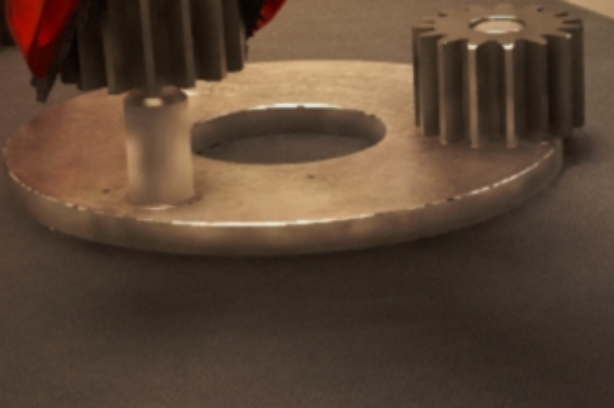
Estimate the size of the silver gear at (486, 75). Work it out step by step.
Actual span ≈ 4.2 cm
Edges: (413, 78), (584, 72)
Span in the image = √((584 - 413)² + (78 - 72)²) = 171 px
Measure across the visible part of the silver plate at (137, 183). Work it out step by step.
Actual span ≈ 13.4 cm
Edges: (3, 173), (562, 144)
Span in the image = √((562 - 3)² + (173 - 144)²) = 560 px
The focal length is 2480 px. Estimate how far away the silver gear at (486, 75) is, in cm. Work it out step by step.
Depth = focal length · actual span / span in the image = 2480 · 4.2 / 171 = 60.9 cm
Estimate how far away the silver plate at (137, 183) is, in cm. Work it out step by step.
Depth = focal length · actual span / span in the image = 2480 · 13.4 / 560 = 59.3 cm
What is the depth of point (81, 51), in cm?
54.0
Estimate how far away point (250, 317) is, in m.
0.517
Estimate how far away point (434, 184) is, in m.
0.574
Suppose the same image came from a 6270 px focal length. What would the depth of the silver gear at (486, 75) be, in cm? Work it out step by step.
Depth = focal length · actual span / span in the image = 6270 · 4.2 / 171 = 154.0 cm
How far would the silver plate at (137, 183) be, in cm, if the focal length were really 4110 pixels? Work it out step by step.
Depth = focal length · actual span / span in the image = 4110 · 13.4 / 560 = 98.3 cm
